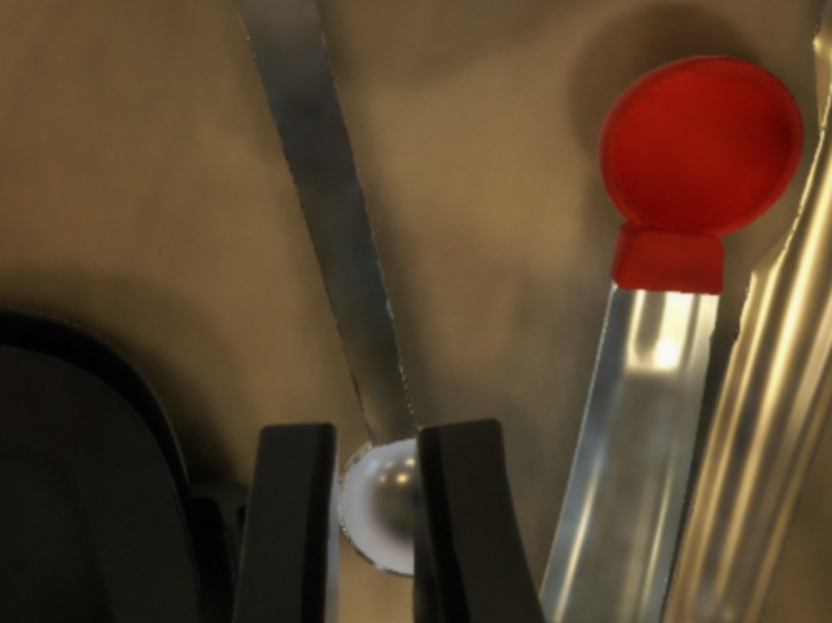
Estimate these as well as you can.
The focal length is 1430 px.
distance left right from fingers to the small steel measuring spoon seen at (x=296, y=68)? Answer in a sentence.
The left/right displacement of the small steel measuring spoon seen at (x=296, y=68) relative to the tool tip is 0.009 m to the left.
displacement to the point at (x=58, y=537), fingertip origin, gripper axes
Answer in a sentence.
For the jaws to reach the point at (x=58, y=537), they need to travel 0.041 m to the left, 0.040 m down and 0.052 m forward.
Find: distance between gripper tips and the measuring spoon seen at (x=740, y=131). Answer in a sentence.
The gap from the gripper tips to the measuring spoon seen at (x=740, y=131) is around 0.079 m.
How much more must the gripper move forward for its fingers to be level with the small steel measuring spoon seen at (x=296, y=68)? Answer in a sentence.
Projected onto the approach axis, the distance from the fingertips to the small steel measuring spoon seen at (x=296, y=68) comes to 0.064 m.
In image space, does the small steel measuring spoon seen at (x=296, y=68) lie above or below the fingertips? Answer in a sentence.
In the photo, the small steel measuring spoon seen at (x=296, y=68) is above the fingertips.
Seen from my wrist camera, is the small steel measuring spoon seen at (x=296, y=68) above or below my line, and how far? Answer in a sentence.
Relative to where the jaws point in the wrist view, the small steel measuring spoon seen at (x=296, y=68) is 0.021 m up.
